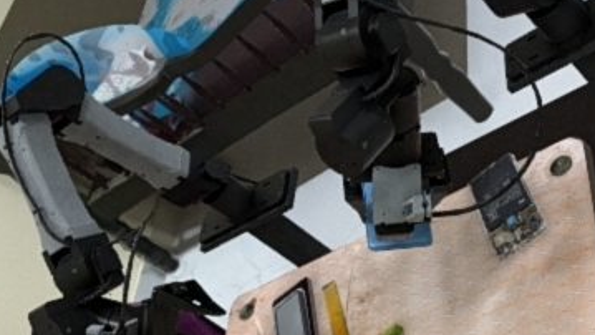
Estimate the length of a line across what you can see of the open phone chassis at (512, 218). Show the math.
Actual size ≈ 7.3 cm
Opposite edges: (487, 236), (536, 202)
Size in pixels = sqrt((536 - 487)^2 + (236 - 202)^2) = 60 px
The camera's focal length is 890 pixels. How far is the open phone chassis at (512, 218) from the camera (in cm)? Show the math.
Distance = focal length * actual size / size in pixels = 890 * 7.3 / 60 = 108.3 cm
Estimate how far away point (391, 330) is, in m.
1.089
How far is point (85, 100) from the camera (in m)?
1.242
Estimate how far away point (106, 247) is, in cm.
114.0
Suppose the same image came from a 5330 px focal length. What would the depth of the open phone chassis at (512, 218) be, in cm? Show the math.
Distance = focal length * actual size / size in pixels = 5330 * 7.3 / 60 = 648.5 cm
